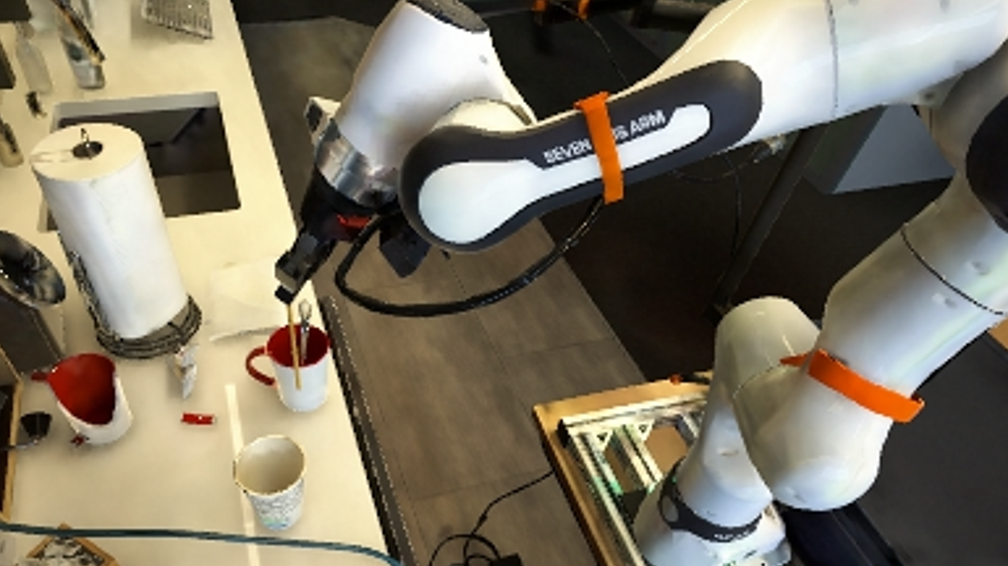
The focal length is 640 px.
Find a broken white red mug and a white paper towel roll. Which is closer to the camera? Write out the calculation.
Broken white red mug: at (82, 402), depth ≈ 94.2 cm
White paper towel roll: at (106, 208), depth ≈ 85.1 cm
Depths: 85.1 < 94.2
Closer: white paper towel roll
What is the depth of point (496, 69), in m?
0.530
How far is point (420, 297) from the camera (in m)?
2.465
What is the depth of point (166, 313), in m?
1.028
